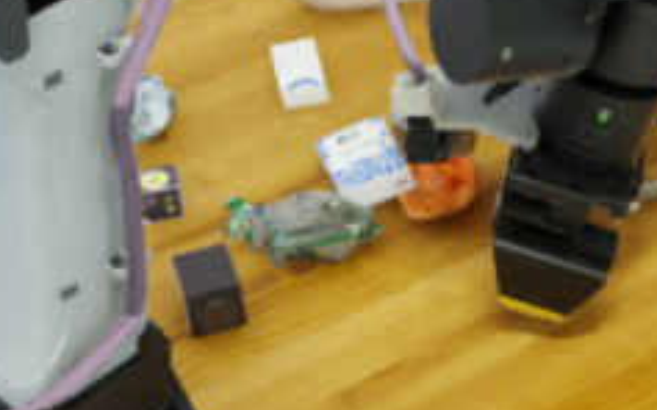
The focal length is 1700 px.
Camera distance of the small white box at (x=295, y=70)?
It's about 1095 mm away.
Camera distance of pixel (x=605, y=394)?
It's about 853 mm away.
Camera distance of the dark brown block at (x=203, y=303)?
It's about 905 mm away.
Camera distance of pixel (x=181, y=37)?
It's about 1171 mm away.
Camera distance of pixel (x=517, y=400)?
It's about 857 mm away.
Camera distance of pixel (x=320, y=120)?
It's about 1073 mm away.
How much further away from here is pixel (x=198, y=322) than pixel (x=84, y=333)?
That's about 274 mm.
